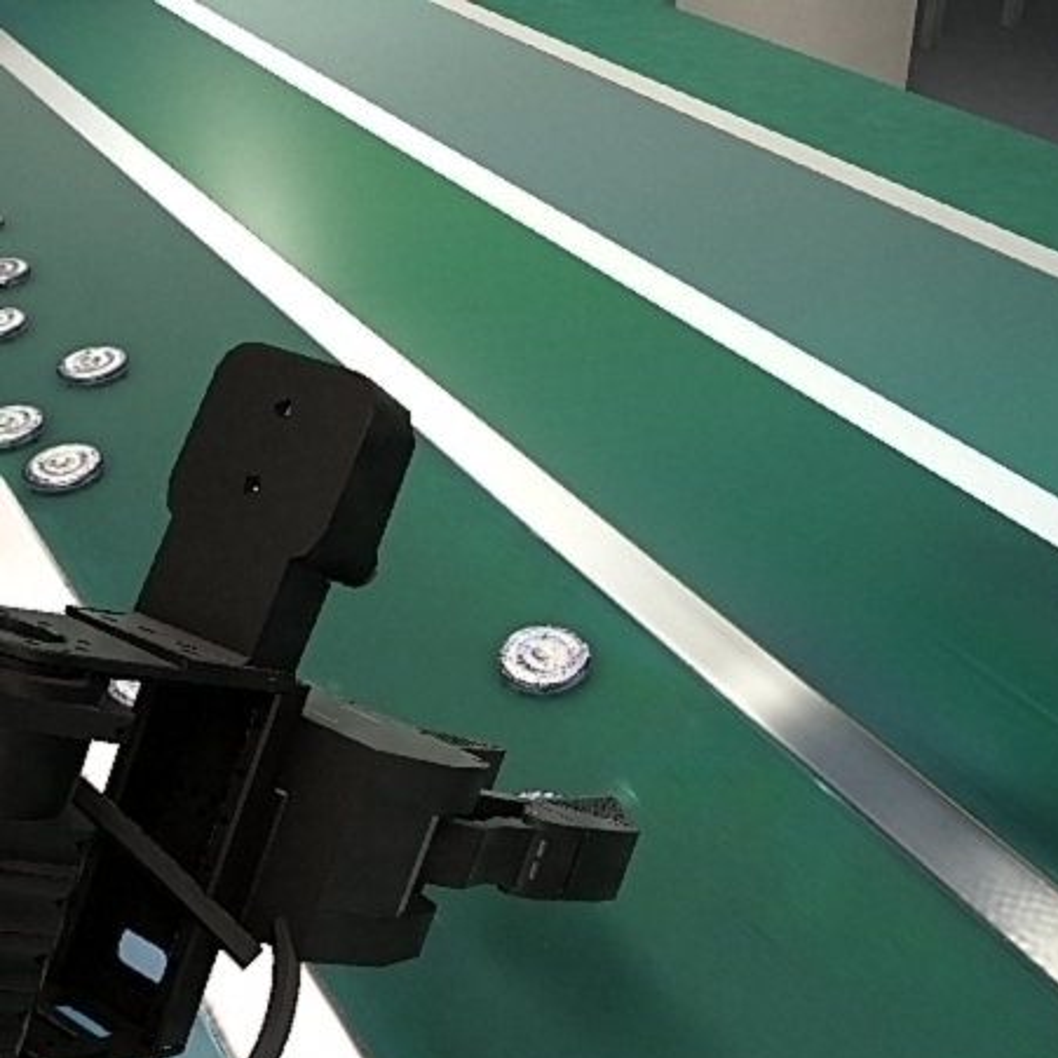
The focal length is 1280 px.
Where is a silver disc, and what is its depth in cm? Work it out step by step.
Location: (102, 367)
Opposite edges: (56, 371), (128, 359)
Size in the image = √((128 − 56)² + (371 − 359)²) = 73 px
True size ≈ 4.8 cm
Depth = focal length × true size / size in the image = 1280 × 4.8 / 73 = 84.2 cm
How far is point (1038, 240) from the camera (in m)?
1.030
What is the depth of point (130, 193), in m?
1.120
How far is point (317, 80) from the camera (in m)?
1.344
